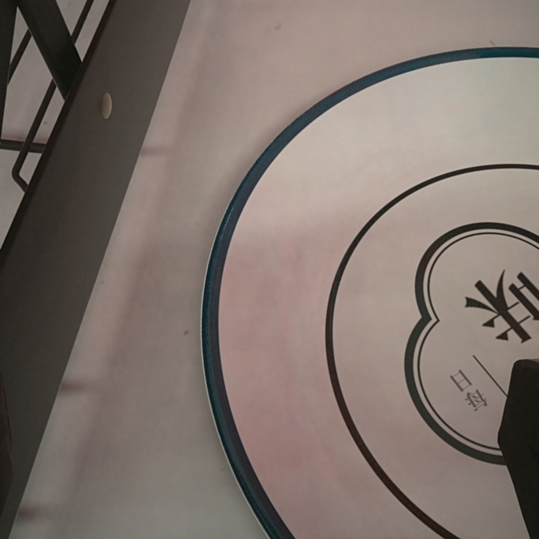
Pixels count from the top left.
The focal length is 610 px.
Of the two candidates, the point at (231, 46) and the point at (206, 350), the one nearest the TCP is the point at (206, 350).
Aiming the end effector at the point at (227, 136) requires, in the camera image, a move up.
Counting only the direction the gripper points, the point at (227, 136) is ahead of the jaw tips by 0.16 m.
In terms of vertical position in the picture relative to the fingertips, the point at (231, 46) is further up.
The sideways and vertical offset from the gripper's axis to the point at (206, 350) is 0.02 m to the left and 0.03 m down.
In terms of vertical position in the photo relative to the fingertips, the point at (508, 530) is further down.
